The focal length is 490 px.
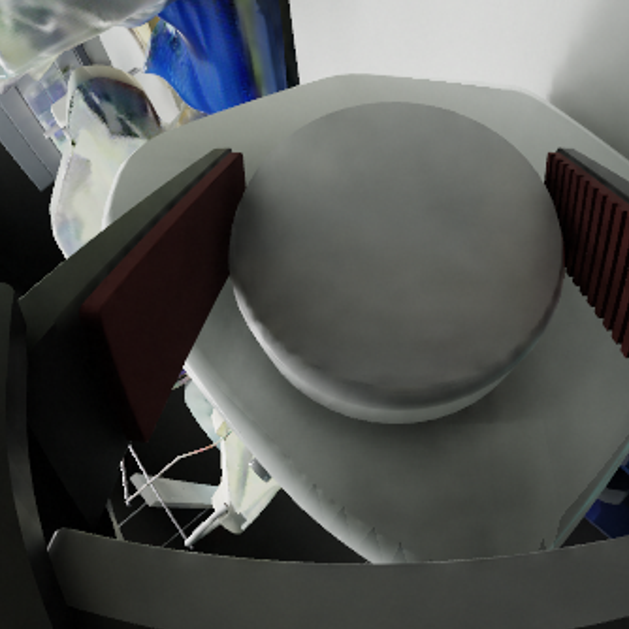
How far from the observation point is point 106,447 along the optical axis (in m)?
0.06

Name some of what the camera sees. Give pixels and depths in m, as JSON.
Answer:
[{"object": "sewing machine handwheel", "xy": [349, 292], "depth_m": 0.088}]

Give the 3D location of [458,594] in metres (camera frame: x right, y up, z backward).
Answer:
(0.007, -0.015, -0.022)

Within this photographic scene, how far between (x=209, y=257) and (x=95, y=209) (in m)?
0.87

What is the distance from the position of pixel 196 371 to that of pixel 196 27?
0.48 m

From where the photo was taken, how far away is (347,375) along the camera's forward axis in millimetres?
84

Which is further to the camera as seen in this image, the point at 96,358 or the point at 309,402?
the point at 309,402

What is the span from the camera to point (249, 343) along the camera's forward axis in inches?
4.61

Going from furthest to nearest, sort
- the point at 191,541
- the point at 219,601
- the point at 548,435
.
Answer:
the point at 191,541
the point at 548,435
the point at 219,601

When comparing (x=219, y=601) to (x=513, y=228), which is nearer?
(x=219, y=601)

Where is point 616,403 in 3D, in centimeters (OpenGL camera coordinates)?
(8.4, -2.8, -11.9)

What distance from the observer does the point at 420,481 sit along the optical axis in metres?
0.10

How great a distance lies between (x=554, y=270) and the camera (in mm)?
86

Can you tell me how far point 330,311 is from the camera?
0.09 metres

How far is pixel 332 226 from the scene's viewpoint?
0.303 feet

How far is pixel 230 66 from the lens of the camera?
0.48m

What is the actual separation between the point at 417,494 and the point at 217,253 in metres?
0.07
